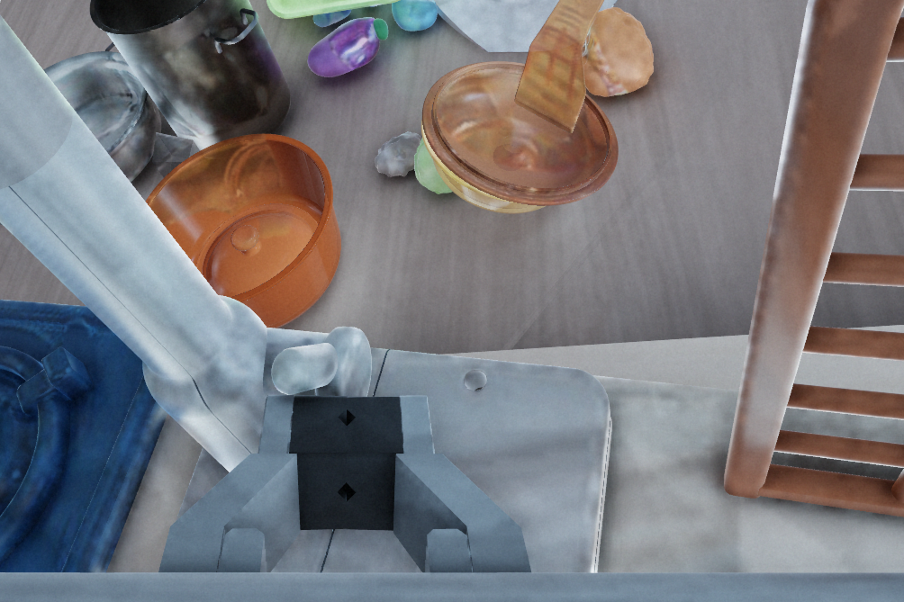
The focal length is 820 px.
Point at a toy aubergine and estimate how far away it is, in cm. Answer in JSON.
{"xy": [357, 47], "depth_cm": 43.1}
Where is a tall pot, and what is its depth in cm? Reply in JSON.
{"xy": [236, 79], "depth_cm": 39.8}
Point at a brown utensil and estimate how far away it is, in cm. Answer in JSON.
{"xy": [546, 74], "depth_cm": 34.1}
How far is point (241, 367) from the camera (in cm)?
15.3
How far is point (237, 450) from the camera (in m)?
0.167
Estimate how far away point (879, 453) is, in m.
0.144
